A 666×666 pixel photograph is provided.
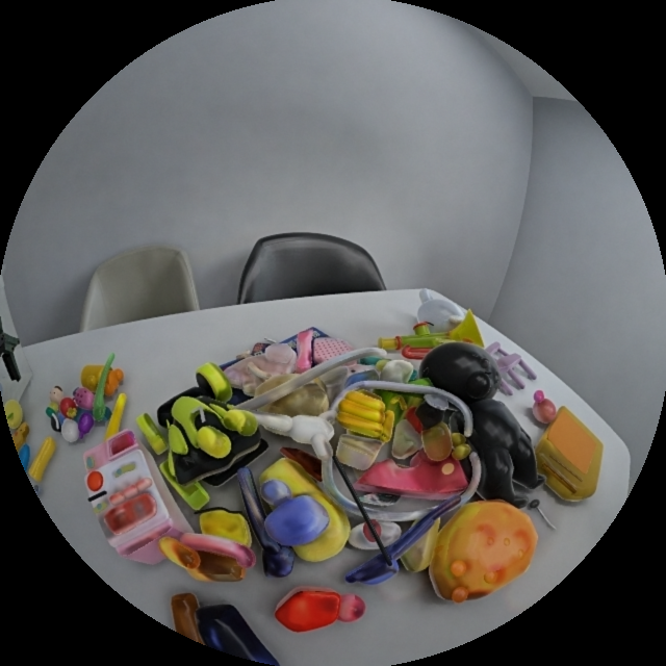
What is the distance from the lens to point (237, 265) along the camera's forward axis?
78.4 centimetres

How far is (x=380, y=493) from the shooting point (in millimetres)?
175

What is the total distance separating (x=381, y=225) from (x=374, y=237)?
6.8 cm

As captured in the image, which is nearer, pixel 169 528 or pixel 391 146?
pixel 169 528

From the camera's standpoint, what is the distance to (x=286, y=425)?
0.587 feet

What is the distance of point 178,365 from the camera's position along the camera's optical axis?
0.989ft

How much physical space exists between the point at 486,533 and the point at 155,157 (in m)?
1.053

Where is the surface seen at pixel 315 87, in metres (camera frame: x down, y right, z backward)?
(-0.883, -0.062, -0.501)

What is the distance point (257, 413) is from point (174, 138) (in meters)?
0.857

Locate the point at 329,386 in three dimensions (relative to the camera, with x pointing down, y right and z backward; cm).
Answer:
(5.4, -0.4, -22.9)

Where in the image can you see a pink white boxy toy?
(114, 470)

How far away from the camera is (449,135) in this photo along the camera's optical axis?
2.579ft

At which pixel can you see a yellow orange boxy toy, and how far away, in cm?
[557,449], 18.5 cm

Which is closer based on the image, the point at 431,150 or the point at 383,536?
the point at 383,536

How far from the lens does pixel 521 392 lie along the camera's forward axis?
12.74 inches

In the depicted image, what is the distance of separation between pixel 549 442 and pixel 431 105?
133.9 centimetres

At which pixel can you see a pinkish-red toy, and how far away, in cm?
(451, 483), 17.6 cm

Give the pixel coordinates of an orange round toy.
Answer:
[487, 531]

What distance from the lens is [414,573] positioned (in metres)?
0.114

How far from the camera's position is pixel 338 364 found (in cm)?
21.7

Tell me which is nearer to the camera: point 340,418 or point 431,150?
point 340,418
